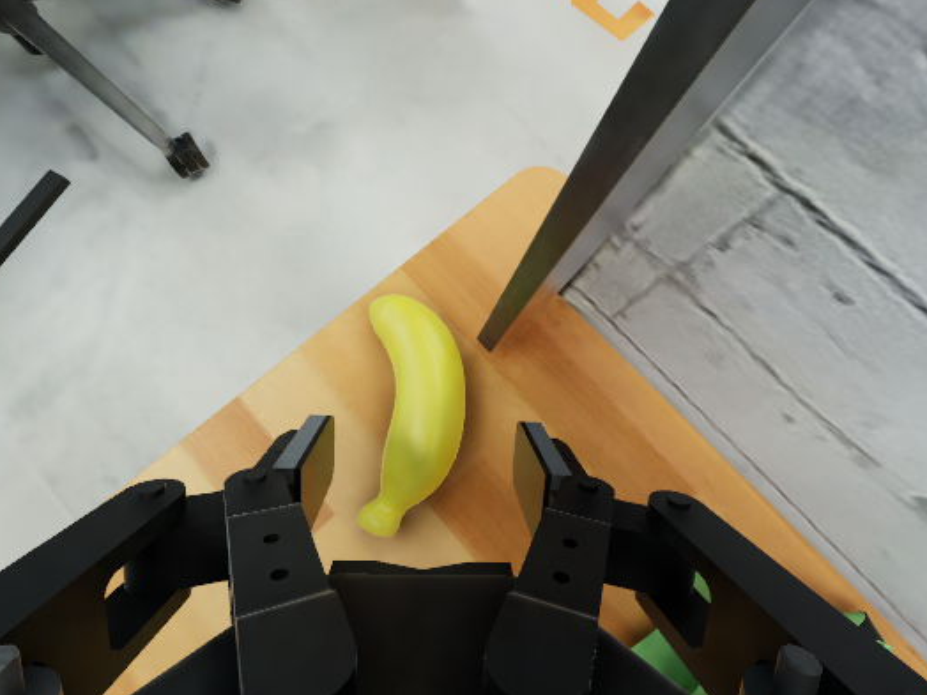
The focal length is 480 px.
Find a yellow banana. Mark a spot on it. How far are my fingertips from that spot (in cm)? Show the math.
Where the fingertips would meet: pixel (424, 452), depth: about 15.0 cm
Yellow banana: pixel (423, 342), depth: about 18.5 cm
Forward = object depth - fingertip depth = 18.5 - 15.0 = 3.5 cm
Right of the fingertips: about -0.3 cm
Down from the fingertips: about -3.3 cm
Total distance = sqrt(forward^2 + right^2 + down^2) = sqrt(3.5^2 + (-0.3)^2 + (-3.3)^2) = 4.8 cm
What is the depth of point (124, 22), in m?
0.911
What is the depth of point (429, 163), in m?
0.887
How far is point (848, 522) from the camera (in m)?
0.180
